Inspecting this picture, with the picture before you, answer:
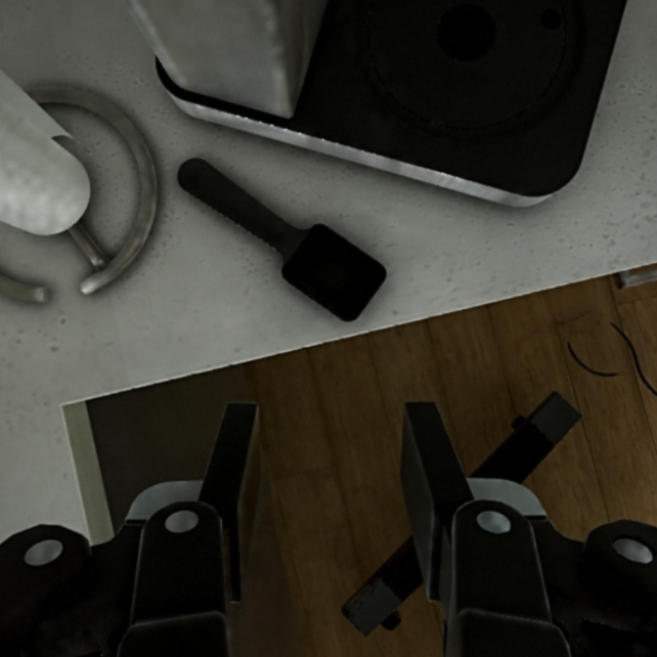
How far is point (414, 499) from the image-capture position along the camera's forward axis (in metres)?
0.116

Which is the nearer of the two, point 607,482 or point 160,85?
point 160,85

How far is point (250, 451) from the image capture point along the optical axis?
4.48 inches

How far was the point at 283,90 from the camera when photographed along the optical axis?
30.0cm

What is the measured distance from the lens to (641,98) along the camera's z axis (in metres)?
0.375

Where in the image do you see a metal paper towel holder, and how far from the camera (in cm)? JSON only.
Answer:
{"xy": [93, 283], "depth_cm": 36.4}

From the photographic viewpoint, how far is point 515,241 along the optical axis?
373 mm

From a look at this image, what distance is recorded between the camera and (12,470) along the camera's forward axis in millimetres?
372

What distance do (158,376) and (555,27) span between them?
32.6 cm

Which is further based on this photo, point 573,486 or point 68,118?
point 573,486

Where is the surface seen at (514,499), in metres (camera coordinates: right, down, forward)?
(0.032, 0.030, 0.100)

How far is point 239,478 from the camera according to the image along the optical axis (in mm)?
102

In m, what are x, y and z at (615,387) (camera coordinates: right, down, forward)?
(0.630, 0.129, 1.276)

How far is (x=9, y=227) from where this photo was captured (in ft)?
1.235

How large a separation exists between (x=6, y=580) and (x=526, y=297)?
4.279ft

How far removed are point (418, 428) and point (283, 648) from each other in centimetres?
100.6

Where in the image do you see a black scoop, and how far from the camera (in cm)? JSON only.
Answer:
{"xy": [343, 285], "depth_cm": 36.6}

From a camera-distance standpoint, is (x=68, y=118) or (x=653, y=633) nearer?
(x=653, y=633)

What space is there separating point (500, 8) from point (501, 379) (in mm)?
1025
